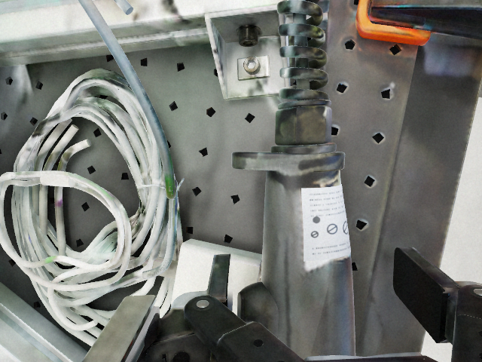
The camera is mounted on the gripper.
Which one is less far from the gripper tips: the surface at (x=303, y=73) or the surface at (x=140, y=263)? surface at (x=303, y=73)
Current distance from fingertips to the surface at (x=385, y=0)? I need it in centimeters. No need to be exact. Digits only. 14
